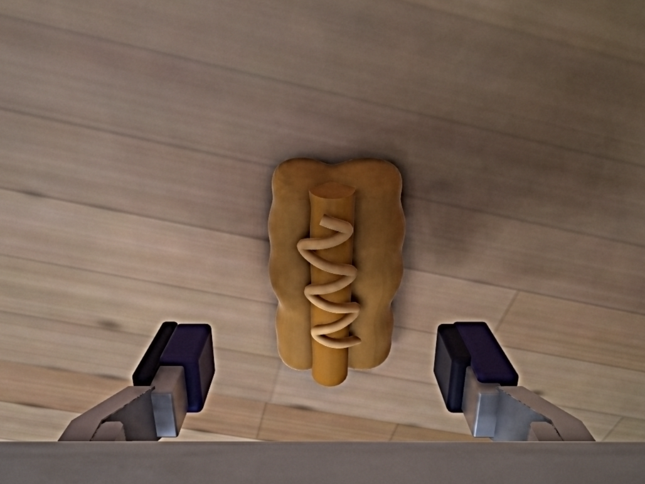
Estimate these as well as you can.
**What's the depth to pixel (140, 248)?
(A) 5.9 cm
(B) 3.2 cm
(C) 10.9 cm
(D) 19.9 cm**
(D)

**Say the depth of pixel (216, 260).
(A) 33.1 cm
(B) 12.3 cm
(C) 20.2 cm
(D) 7.5 cm**
(C)

**Give the depth of the hot dog toy at (323, 321) relative to the camera.
(A) 13.1 cm
(B) 26.2 cm
(C) 18.5 cm
(D) 37.0 cm**
(C)

**Say the depth of pixel (407, 407).
(A) 12.2 cm
(B) 2.9 cm
(C) 5.9 cm
(D) 25.3 cm**
(D)

